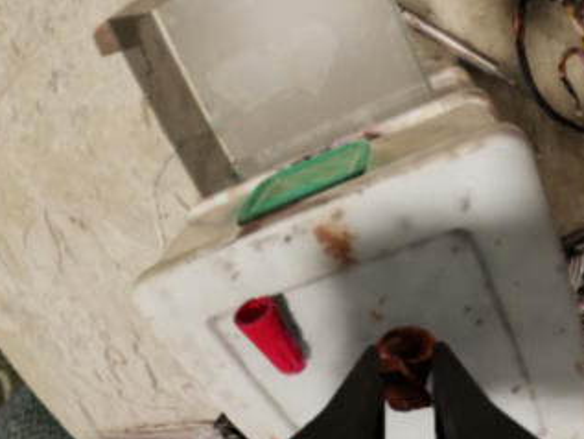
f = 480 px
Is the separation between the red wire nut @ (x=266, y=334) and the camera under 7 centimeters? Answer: No
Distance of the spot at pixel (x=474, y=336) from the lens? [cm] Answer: About 13.4 centimeters
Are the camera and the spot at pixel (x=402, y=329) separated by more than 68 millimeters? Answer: Yes
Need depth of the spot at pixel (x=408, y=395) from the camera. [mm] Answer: About 101 millimeters
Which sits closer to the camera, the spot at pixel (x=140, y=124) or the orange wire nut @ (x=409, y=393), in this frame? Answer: The orange wire nut @ (x=409, y=393)
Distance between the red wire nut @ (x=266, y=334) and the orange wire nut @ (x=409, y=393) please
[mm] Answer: About 46 millimeters
